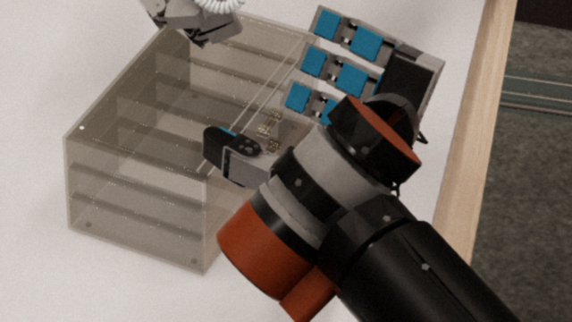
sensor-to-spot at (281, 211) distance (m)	1.21
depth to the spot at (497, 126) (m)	2.79
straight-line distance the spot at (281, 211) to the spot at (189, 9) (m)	0.41
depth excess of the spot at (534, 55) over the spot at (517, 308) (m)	0.43
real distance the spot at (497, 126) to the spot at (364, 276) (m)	1.64
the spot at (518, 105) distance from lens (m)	2.81
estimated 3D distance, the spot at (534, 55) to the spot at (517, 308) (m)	0.57
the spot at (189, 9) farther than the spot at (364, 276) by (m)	0.41
